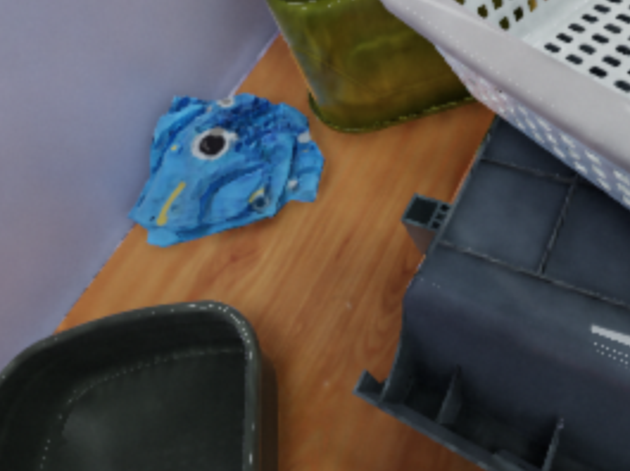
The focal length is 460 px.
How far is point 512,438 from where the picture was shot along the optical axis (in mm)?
235

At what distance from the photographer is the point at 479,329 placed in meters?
0.198

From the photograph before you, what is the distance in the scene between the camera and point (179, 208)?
529mm

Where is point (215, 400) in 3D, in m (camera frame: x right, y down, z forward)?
(-0.076, 0.134, 0.419)

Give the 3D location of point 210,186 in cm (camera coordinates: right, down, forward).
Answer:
(-10.3, -5.5, 51.4)

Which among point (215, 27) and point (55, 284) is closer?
point (55, 284)

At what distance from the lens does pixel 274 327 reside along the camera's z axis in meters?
0.429

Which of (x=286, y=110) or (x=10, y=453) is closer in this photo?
(x=10, y=453)

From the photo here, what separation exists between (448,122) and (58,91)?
1.281 ft

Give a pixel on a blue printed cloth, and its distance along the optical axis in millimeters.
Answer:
[200, 191], 526 millimeters

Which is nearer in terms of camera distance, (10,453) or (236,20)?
(10,453)

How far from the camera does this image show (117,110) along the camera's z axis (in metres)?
0.553

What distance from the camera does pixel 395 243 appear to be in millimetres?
412

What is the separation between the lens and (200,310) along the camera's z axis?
0.389 metres

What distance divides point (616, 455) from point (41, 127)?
0.543 m

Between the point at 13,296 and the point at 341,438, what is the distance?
1.227 feet

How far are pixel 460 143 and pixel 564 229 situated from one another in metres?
0.258

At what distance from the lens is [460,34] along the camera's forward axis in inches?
4.92
